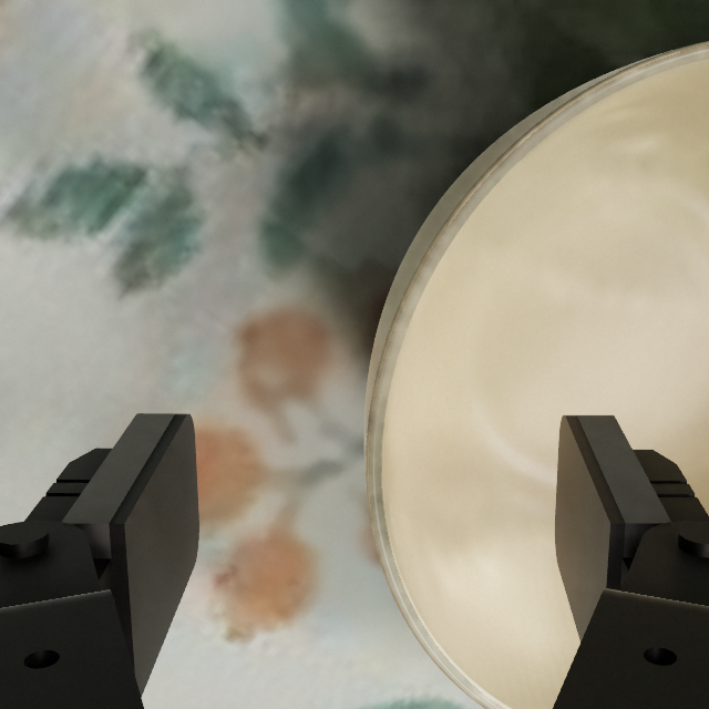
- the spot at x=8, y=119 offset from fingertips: 2.3 inches left, 1.8 inches up, 1.8 inches forward
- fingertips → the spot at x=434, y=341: 2.3 inches
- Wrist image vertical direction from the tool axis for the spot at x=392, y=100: up
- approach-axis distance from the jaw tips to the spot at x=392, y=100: 2.5 inches
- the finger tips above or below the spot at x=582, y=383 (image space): below
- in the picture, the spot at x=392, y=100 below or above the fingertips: above
